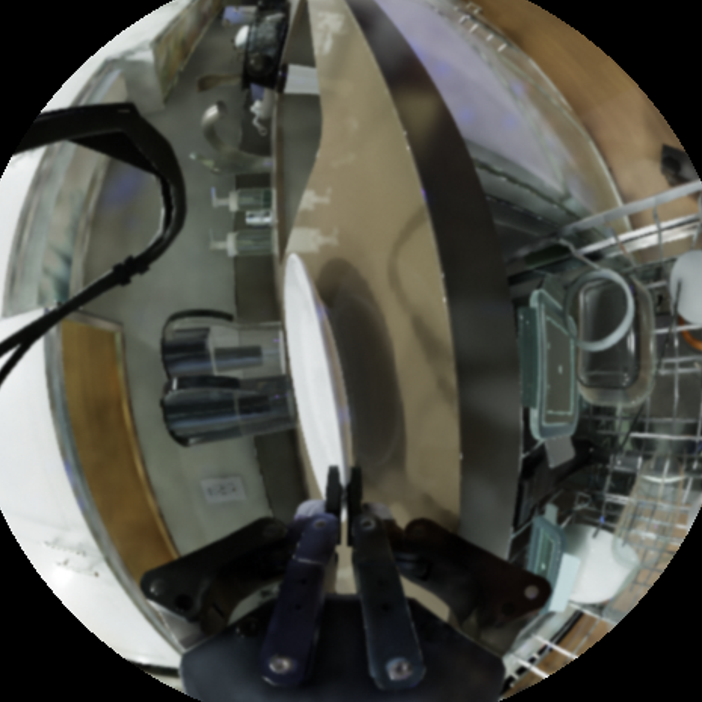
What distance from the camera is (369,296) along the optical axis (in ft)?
0.456

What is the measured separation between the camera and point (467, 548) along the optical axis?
0.067 meters

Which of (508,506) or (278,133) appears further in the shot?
(278,133)

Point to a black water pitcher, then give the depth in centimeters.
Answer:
(246, 405), 45.3 centimeters

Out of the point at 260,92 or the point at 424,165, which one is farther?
the point at 260,92

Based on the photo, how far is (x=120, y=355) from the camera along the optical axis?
50.5cm

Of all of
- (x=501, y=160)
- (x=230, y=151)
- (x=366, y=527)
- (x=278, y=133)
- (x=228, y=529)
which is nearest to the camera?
(x=366, y=527)

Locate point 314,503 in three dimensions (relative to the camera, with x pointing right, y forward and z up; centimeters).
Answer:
(-1.6, 10.3, -6.6)

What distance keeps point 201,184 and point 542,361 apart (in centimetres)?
89.8

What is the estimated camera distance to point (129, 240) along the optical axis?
529 mm

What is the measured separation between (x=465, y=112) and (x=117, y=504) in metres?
0.817

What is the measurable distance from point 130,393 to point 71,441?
297 mm

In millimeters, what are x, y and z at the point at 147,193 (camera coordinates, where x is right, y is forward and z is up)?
(-620, 541, 471)

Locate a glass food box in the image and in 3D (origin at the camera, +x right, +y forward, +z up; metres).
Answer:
(633, 369), at (0.257, 0.145, -0.019)

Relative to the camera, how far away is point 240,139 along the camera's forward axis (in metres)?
0.621

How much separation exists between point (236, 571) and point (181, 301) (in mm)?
696

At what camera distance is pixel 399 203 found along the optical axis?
0.098 m

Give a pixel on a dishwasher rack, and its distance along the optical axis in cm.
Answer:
(625, 465), 18.2 cm

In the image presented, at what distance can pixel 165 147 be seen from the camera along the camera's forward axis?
0.036 meters

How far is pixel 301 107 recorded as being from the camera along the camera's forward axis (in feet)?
1.810

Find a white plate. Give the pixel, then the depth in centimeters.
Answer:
(323, 364), 10.7 centimeters
